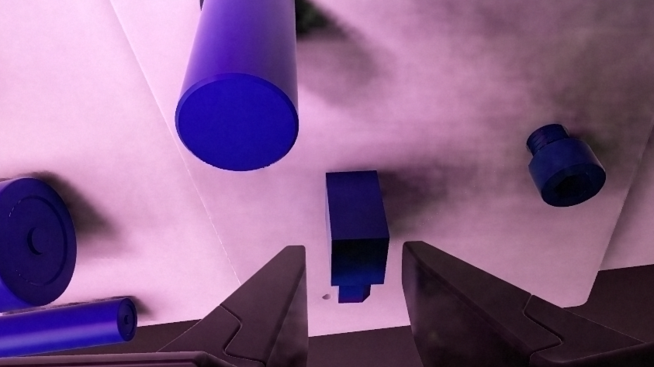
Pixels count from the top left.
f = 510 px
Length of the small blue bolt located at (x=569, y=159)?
About 19 mm
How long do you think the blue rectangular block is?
About 32 mm
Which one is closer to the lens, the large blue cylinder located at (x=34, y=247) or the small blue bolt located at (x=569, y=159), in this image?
The small blue bolt
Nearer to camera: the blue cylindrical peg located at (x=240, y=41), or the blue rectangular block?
The blue cylindrical peg
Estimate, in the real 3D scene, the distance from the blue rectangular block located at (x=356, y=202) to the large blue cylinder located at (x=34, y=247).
About 82 mm
